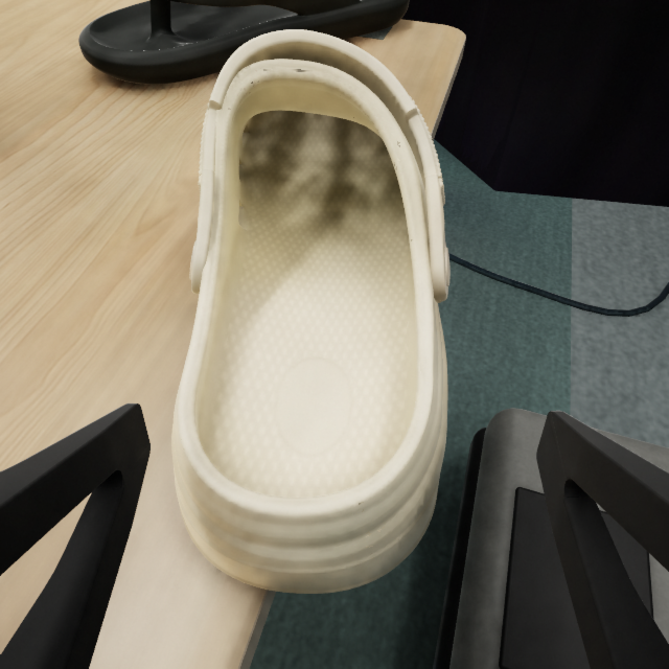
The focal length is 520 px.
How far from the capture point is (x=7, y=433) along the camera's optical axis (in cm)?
19.3

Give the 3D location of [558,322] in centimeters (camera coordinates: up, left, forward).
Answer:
(2.5, -46.8, 108.5)

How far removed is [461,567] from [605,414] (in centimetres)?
45.6

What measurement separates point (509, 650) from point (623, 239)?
42.06 inches

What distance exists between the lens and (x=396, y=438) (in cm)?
15.3

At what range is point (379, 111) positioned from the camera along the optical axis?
17.4cm

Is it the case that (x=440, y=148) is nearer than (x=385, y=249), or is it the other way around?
(x=385, y=249)

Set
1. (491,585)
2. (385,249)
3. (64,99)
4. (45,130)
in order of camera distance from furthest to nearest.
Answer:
(491,585) > (64,99) > (45,130) > (385,249)

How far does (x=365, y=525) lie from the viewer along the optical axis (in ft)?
0.42

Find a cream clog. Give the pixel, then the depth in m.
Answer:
(269, 450), 0.155 m

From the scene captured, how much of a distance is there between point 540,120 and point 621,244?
35.5cm

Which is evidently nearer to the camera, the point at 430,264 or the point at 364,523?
the point at 364,523

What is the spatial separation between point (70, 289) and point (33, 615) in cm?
18.1

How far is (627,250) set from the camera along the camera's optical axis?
4.075 feet

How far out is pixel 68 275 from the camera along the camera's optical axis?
249 mm

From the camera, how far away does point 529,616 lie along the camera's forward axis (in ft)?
1.77

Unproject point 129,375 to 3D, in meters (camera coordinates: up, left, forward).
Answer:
(-0.017, 0.083, 0.211)

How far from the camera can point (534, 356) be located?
3.358 feet
